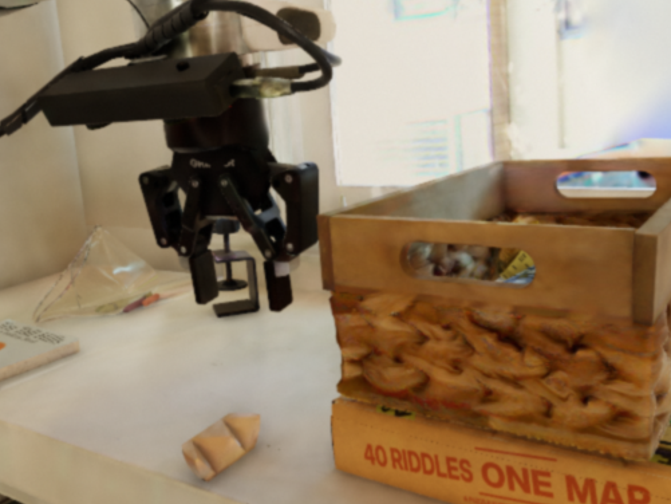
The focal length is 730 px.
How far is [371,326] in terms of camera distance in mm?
461

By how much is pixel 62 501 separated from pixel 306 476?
23.0cm

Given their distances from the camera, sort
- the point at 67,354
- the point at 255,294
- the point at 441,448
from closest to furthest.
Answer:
1. the point at 441,448
2. the point at 67,354
3. the point at 255,294

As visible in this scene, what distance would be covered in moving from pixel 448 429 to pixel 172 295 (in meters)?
0.618

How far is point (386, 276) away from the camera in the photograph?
0.442 m

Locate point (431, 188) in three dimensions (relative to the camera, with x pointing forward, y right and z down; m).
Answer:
(0.571, 0.074, -0.050)

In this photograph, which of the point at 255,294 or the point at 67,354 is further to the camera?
the point at 255,294

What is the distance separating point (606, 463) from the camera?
40.8cm

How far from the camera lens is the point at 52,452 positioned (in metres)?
0.589

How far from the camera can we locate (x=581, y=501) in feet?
1.373

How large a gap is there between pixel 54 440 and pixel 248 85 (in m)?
0.366

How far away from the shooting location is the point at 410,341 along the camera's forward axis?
0.447 metres

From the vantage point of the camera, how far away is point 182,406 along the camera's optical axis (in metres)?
0.633

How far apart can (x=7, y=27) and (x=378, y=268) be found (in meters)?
0.903

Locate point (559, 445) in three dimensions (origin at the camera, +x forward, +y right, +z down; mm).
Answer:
(425, 124, 108)

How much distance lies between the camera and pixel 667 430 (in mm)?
417

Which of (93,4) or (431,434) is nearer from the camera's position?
(431,434)
